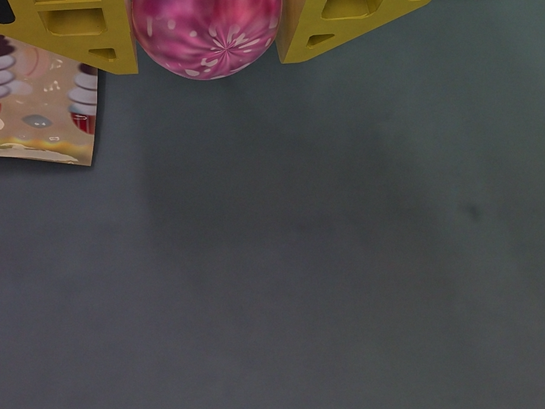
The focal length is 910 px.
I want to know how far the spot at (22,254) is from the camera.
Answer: The spot at (22,254) lies at roughly 207 mm from the camera.
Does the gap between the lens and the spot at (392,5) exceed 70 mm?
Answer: Yes
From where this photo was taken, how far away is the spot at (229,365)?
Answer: The camera's distance to the spot at (229,365) comes out to 193 mm.
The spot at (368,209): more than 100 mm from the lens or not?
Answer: Yes
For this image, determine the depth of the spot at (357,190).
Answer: From the lens, the spot at (357,190) is about 223 mm away.
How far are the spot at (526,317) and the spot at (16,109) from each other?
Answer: The real-world distance between the spot at (526,317) and the spot at (16,109) is approximately 130 mm.
